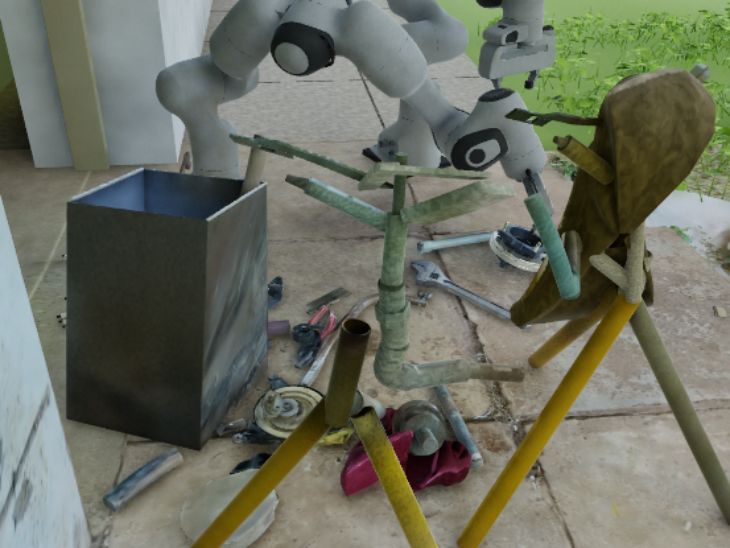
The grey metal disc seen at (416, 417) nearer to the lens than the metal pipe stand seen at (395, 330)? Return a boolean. False
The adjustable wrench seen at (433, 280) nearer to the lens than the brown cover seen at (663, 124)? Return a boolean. False
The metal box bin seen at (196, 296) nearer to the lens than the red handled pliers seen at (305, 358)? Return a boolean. True
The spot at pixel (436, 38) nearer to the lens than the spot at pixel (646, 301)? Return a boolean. False
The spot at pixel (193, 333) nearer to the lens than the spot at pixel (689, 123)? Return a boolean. False
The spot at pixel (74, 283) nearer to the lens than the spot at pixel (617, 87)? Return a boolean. False
